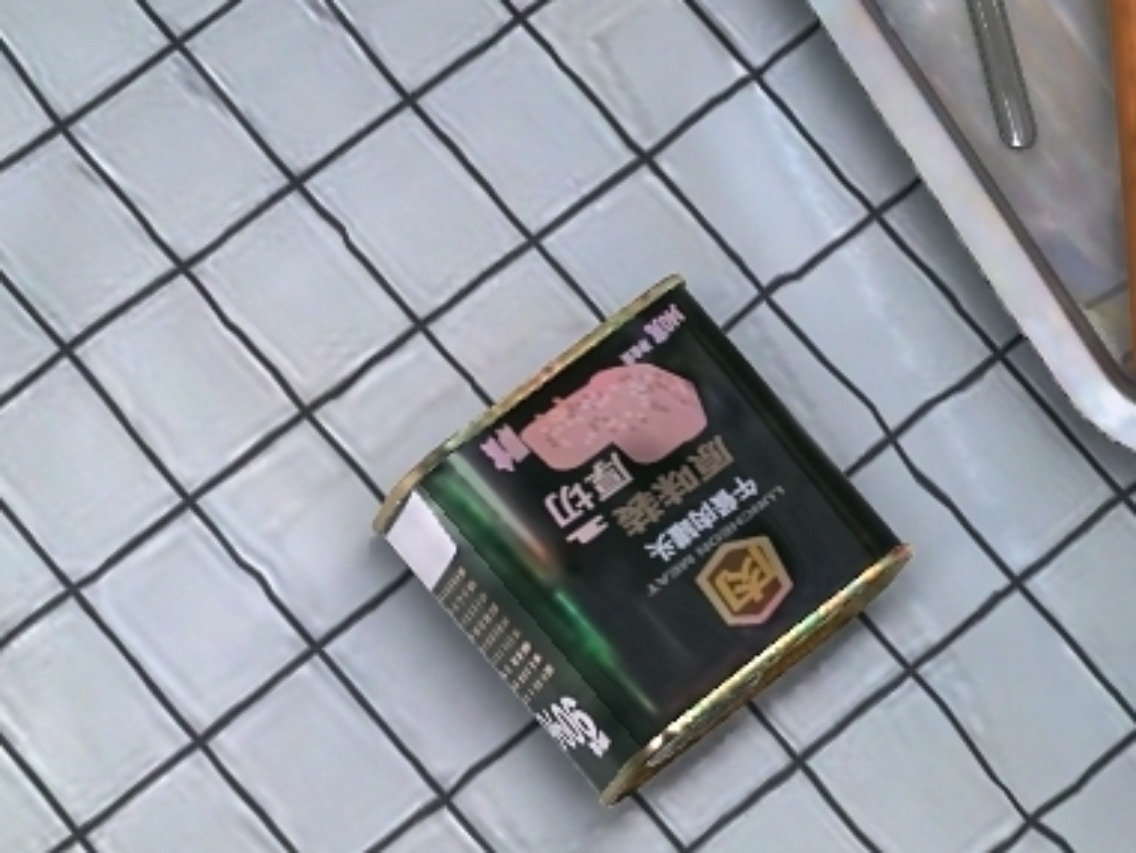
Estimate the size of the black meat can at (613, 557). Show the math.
Actual size: about 9.3 cm
Edge pixels: (490, 661), (789, 411)
Apparent size = sqrt((789 - 490)^2 + (661 - 411)^2) = 390 px
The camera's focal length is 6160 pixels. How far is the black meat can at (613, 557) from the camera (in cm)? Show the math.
Distance = focal length * actual size / apparent size = 6160 * 9.3 / 390 = 146.9 cm
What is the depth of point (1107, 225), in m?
1.558
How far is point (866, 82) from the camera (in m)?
1.541
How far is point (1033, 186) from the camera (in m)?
1.557
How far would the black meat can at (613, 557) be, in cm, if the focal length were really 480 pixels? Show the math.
Distance = focal length * actual size / apparent size = 480 * 9.3 / 390 = 11.4 cm
